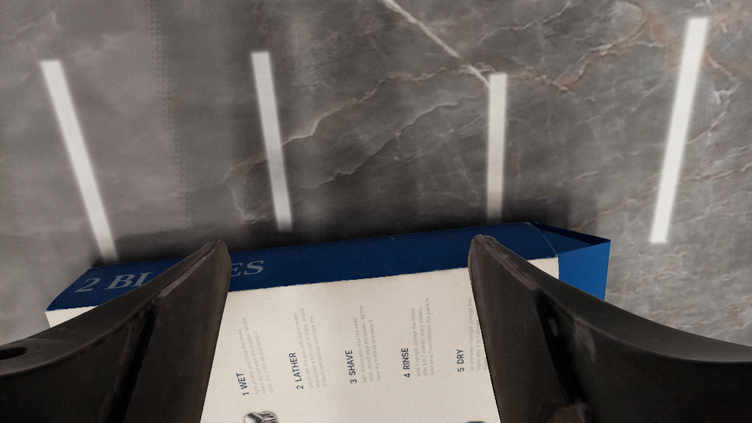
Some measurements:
How far sideways must you move the gripper to be aligned with pixel (225, 165)? Report lengths in centimeters. -> left 5.0 cm
Could you estimate how far pixel (26, 66) is from the fingertips of the gripper? Report lengths in centimeters. -> approximately 13.5 cm
How far away is pixel (84, 223) from the hand's fingertips? Report lengths in centimeters. -> approximately 12.3 cm
fingertips to pixel (225, 165), forward component along the tool axis only? Report lengths in centimeters. -> approximately 5.0 cm
